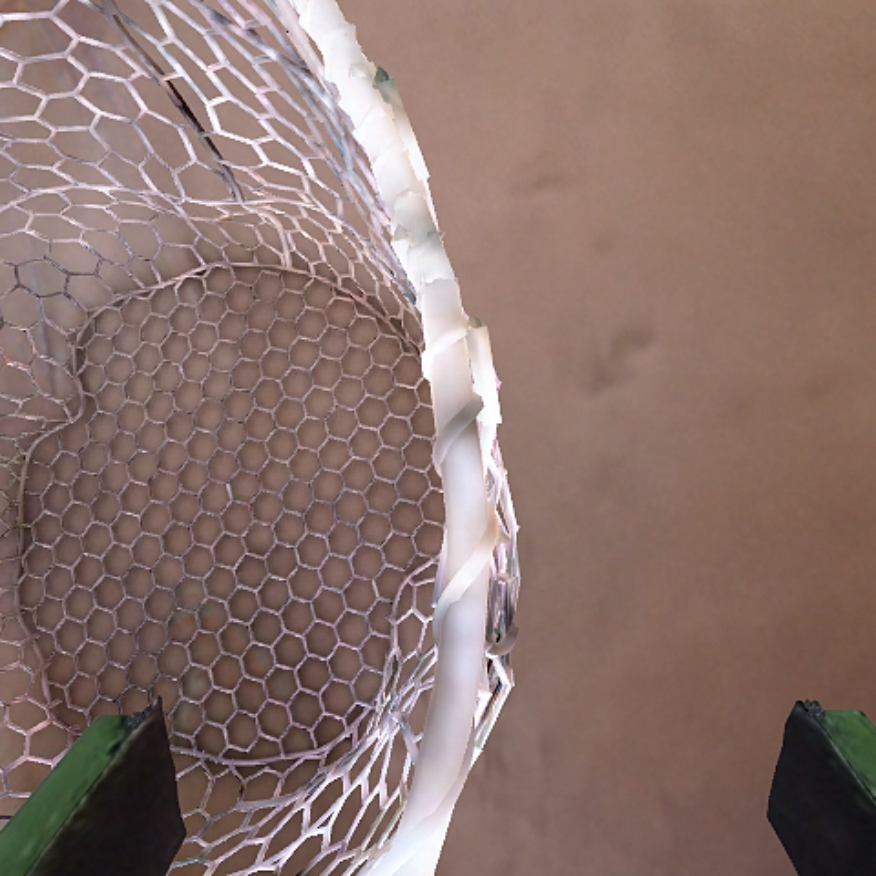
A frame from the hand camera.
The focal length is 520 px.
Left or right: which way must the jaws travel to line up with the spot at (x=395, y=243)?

Should be left.

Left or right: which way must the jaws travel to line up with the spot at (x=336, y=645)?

Should be left.

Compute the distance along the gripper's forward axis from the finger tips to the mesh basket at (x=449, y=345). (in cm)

2.8 centimeters ahead.

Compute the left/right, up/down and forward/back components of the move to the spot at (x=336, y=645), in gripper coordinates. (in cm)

Move 13.0 centimeters left, 26.0 centimeters down and 32.2 centimeters forward.

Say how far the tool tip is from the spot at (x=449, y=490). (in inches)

I estimate 1.3 inches.

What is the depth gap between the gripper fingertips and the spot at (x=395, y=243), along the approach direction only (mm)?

Something like 37 millimeters.

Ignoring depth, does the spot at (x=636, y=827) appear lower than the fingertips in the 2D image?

Yes.

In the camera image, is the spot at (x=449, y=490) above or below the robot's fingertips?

In the camera image, the spot at (x=449, y=490) is above the robot's fingertips.

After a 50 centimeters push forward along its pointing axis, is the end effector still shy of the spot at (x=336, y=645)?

no

